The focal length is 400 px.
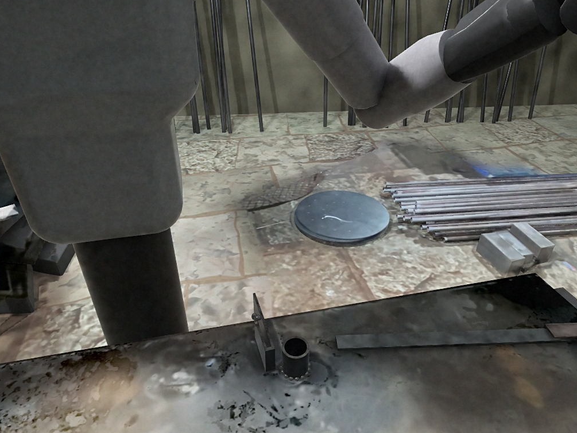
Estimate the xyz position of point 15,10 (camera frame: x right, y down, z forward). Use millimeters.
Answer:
(-225, -170, 327)

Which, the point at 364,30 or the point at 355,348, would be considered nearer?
the point at 355,348

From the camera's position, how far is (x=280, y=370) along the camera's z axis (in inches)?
18.02

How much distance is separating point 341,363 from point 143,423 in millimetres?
222

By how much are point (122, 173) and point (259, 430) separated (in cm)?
30.7

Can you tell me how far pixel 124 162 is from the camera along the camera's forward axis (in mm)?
434

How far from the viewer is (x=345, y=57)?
51.4 cm

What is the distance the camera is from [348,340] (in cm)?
48.7

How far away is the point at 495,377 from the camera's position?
1.481 ft

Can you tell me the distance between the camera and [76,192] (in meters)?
0.439

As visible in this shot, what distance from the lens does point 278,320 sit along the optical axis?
20.55 inches

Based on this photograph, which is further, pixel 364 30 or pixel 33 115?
pixel 364 30

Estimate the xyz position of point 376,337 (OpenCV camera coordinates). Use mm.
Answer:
(109, 150, 491)

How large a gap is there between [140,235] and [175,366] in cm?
17.0

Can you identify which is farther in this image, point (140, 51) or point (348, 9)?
point (348, 9)

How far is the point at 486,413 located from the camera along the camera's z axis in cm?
41.5

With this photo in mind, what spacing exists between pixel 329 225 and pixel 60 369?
169.0 cm

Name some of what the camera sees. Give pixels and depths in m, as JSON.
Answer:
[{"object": "grey flat steel bar", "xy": [565, 336], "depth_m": 0.489}, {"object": "upright pipe jig", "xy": [298, 351], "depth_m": 0.463}, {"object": "round metal disc", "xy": [320, 222], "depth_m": 2.099}]
